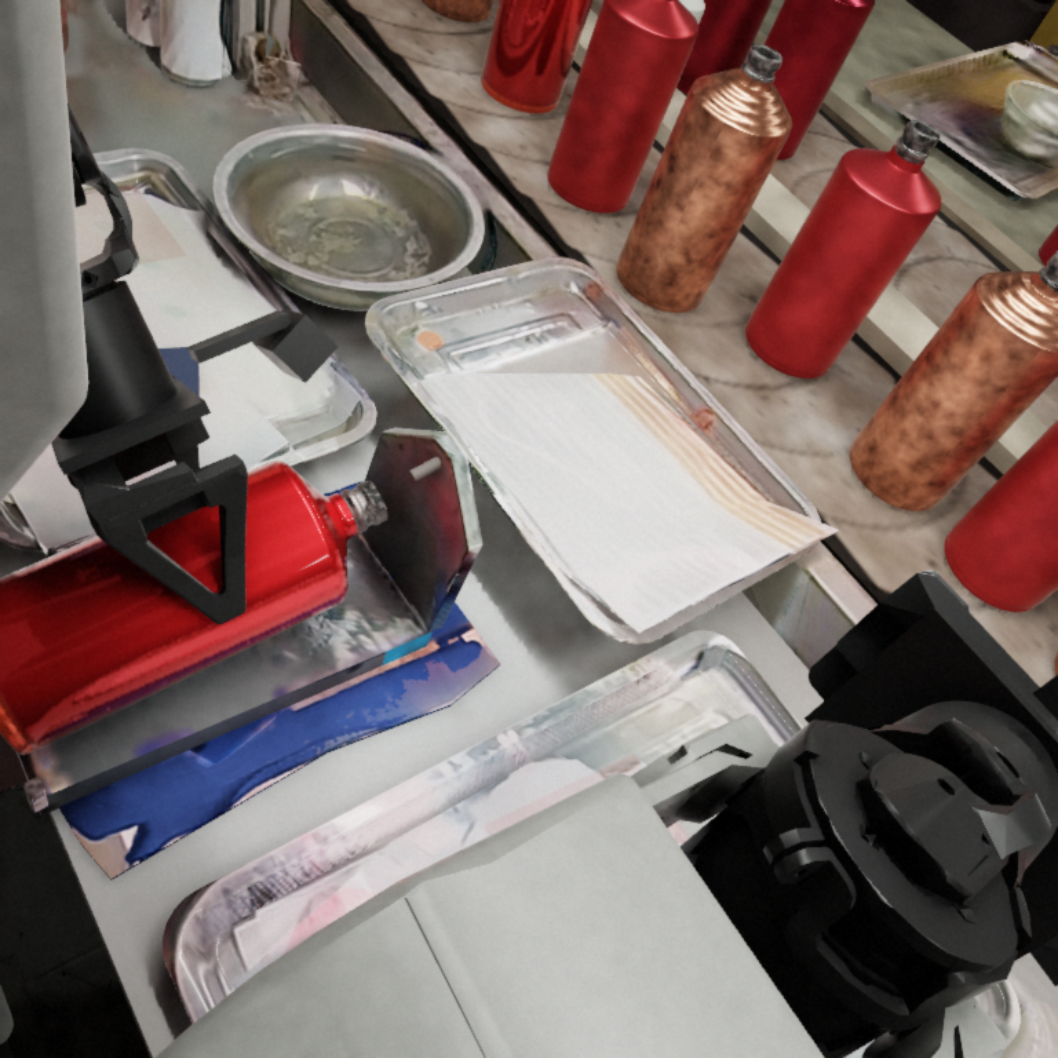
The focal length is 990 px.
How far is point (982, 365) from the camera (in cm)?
64.0
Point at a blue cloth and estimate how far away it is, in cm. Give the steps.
Location: (437, 677)
Edge pixels: (81, 845), (482, 639)
Span in pixels = sqrt((482 - 81)^2 + (845 - 639)^2) = 451 px
Real span: about 24.7 cm
Distance from the camera = focal length * real span / span in pixels = 990 * 24.7 / 451 = 54.2 cm
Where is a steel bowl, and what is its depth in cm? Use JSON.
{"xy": [365, 208], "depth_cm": 84.4}
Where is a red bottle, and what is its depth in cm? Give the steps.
Location: (813, 285)
Edge pixels: (807, 216), (893, 275)
Span in pixels = sqrt((893 - 807)^2 + (275 - 216)^2) = 104 px
Real span: about 7.8 cm
Distance from the camera = focal length * real span / span in pixels = 990 * 7.8 / 104 = 74.2 cm
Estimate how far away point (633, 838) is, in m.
0.20
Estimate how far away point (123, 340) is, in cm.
43.4
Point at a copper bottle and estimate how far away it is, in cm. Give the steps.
Location: (726, 182)
Edge pixels: (643, 304), (771, 48)
Span in pixels = sqrt((771 - 643)^2 + (304 - 48)^2) = 286 px
Real span: about 20.5 cm
Distance from the camera = focal length * real span / span in pixels = 990 * 20.5 / 286 = 71.0 cm
